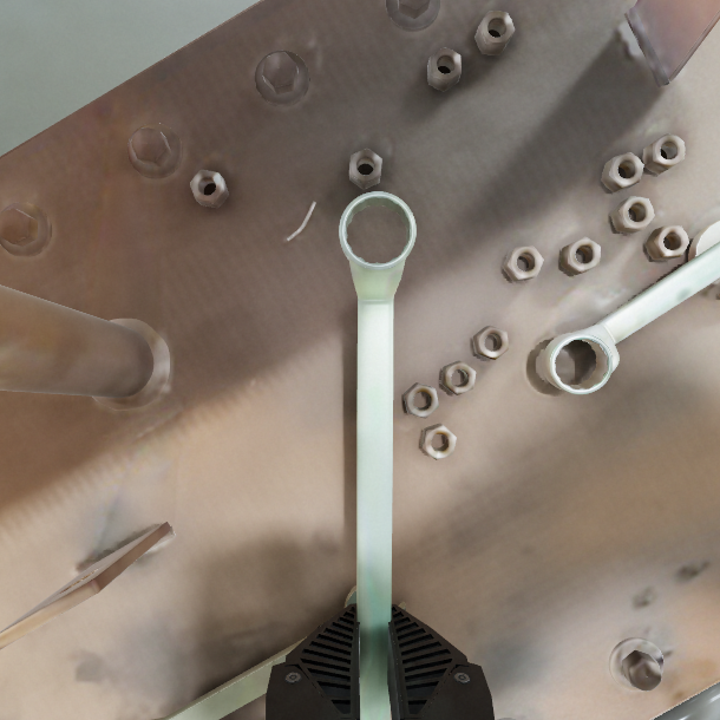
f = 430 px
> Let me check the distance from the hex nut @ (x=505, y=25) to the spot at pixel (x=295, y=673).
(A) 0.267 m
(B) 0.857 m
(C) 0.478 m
A
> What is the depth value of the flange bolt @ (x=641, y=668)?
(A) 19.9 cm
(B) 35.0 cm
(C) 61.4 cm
A
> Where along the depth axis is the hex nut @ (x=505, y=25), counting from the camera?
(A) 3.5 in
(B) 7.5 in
B
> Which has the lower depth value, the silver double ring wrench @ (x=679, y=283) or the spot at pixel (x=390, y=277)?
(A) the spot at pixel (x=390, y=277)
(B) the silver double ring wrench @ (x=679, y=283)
A
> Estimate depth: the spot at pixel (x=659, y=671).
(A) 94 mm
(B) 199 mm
B
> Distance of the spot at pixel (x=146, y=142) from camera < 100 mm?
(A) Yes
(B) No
B
